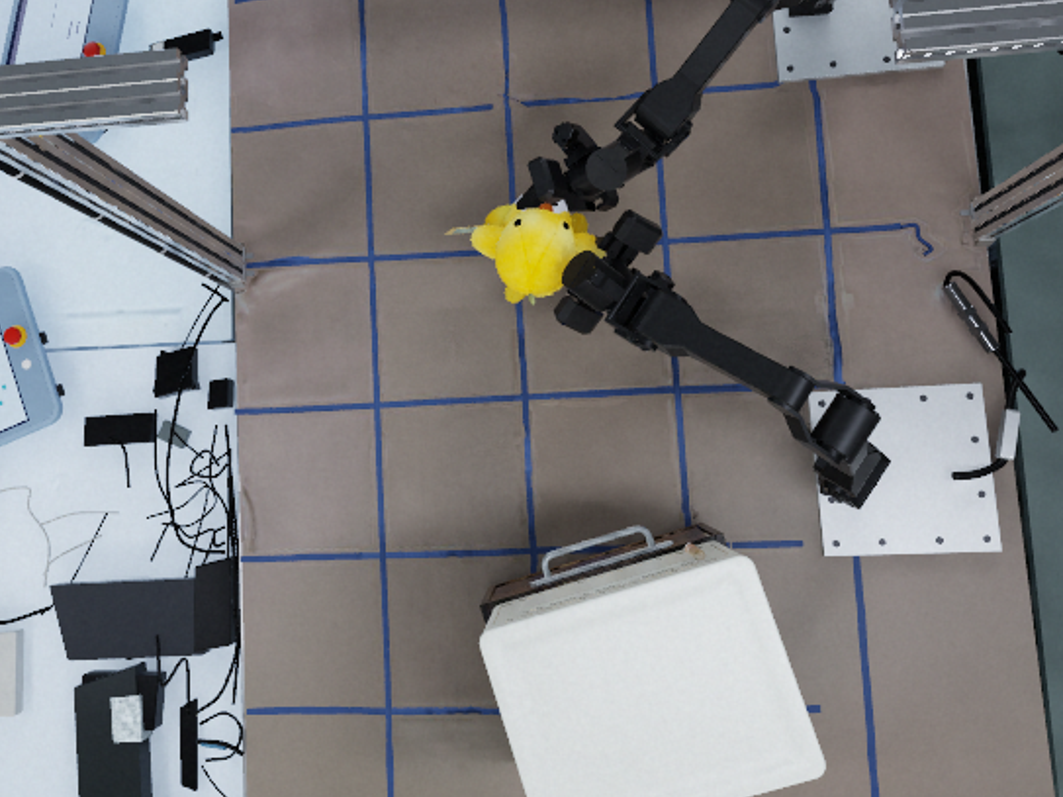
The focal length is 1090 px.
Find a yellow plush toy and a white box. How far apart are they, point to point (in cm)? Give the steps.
Yellow plush toy: at (537, 269), depth ≈ 147.0 cm
White box: at (658, 696), depth ≈ 123.7 cm
Difference in the image plane ≈ 50.9 cm
Depth difference = 147.0 − 123.7 = 23.3 cm
Distance = √(difference in the image plane² + depth difference²) = √(50.9² + 23.3²) = 56.0 cm
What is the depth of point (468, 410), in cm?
175.5
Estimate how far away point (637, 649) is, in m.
1.248
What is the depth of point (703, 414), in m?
1.697
